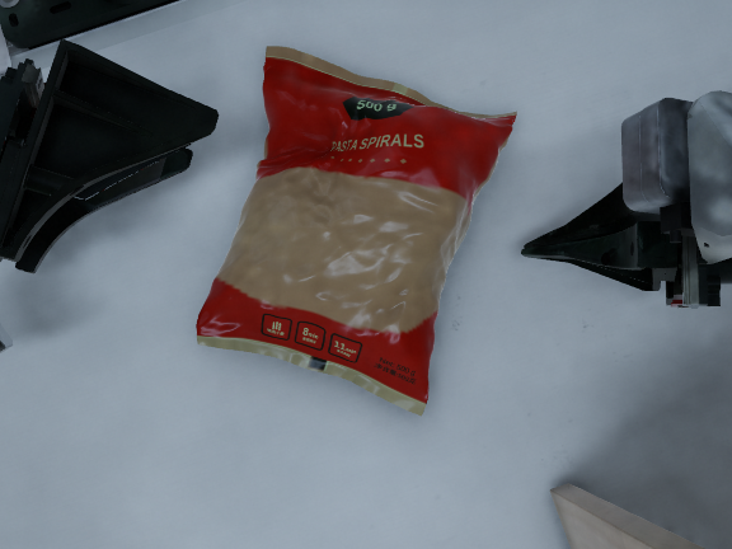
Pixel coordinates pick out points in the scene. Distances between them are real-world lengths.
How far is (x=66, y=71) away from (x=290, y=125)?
0.525 ft

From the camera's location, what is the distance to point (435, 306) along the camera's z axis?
0.439 meters

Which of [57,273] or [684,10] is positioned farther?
[684,10]

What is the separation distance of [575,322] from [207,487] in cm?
26.9

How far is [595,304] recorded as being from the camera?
477mm

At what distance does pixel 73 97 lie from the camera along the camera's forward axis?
313 millimetres

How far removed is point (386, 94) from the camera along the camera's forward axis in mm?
472

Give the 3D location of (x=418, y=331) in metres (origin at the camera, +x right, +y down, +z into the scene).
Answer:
(0.032, 0.035, 0.430)

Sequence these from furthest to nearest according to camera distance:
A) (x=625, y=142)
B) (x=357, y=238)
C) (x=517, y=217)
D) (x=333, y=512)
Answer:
(x=517, y=217) → (x=333, y=512) → (x=357, y=238) → (x=625, y=142)

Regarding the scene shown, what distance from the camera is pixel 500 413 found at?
465 millimetres

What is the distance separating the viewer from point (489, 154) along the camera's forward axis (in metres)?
0.448

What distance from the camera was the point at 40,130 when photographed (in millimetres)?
304

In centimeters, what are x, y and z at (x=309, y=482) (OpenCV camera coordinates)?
(-3.7, 13.7, 45.7)

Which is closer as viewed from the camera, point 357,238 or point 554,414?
point 357,238

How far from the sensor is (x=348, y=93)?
1.508 ft

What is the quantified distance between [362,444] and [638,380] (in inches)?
7.38

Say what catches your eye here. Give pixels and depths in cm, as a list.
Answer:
- red pasta bag [298, 295]: 42.2 cm

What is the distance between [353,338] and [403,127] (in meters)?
0.133
